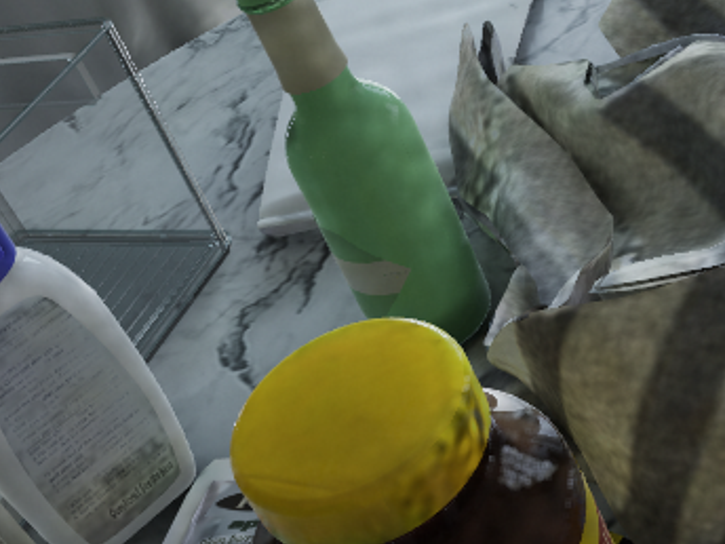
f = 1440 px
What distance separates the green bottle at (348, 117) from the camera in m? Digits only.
0.511
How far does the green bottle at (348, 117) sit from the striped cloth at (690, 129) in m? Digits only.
0.125
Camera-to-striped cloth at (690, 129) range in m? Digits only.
0.519
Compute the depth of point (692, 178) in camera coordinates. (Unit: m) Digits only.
0.519
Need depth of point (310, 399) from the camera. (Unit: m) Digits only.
0.316
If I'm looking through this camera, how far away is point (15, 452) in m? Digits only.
0.514
